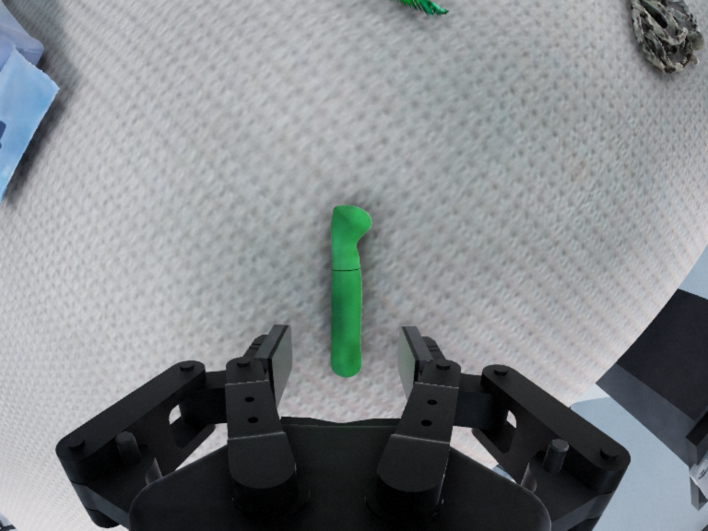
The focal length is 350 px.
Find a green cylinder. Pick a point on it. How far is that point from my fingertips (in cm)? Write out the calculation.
Where the fingertips would meet: pixel (344, 349), depth ≈ 15.0 cm
Green cylinder: pixel (348, 328), depth ≈ 15.6 cm
Forward = object depth - fingertip depth = 15.6 - 15.0 = 0.6 cm
Right of the fingertips ≈ 0.2 cm
Down from the fingertips ≈ -0.9 cm
Total distance = √(forward² + right² + down²) = √(0.6² + 0.2² + (-0.9)²) = 1.1 cm
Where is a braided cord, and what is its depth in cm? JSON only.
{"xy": [655, 14], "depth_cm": 12.1}
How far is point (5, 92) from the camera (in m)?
0.111
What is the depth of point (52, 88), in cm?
12.6
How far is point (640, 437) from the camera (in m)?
1.087
